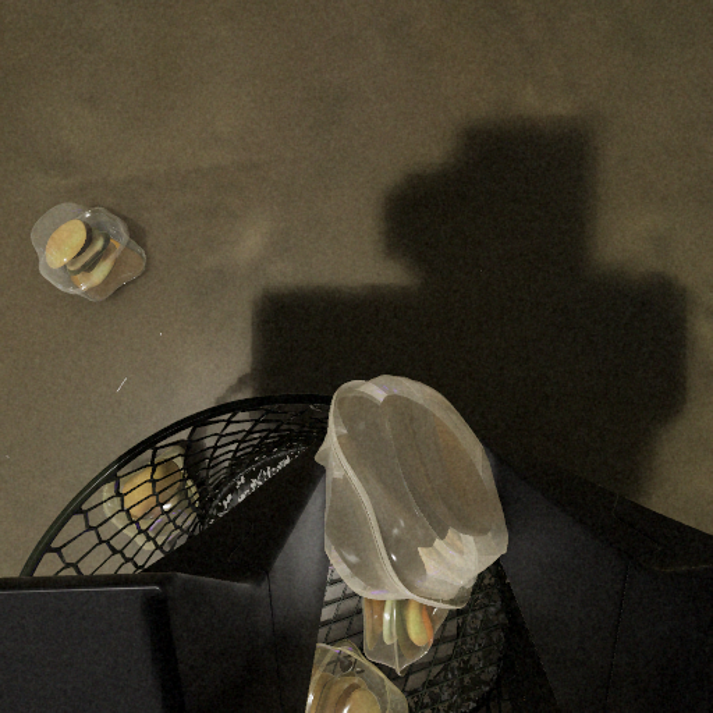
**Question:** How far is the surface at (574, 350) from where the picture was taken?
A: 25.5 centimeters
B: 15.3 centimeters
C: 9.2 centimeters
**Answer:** A

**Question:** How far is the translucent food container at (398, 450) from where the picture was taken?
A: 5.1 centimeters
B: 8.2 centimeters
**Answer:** B

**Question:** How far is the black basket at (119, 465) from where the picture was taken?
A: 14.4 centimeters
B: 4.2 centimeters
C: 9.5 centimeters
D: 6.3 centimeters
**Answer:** A

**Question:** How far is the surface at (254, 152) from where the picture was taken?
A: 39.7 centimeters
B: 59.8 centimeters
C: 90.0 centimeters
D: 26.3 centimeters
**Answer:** D

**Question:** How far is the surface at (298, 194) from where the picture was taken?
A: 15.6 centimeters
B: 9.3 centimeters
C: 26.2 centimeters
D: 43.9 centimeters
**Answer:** C

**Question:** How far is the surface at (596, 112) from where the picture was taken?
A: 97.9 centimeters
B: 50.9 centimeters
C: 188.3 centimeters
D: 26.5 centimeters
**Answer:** D

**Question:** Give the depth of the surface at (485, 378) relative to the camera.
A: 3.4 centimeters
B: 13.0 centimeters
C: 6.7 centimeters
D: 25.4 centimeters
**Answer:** D

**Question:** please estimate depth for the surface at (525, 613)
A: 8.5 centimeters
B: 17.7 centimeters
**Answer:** A

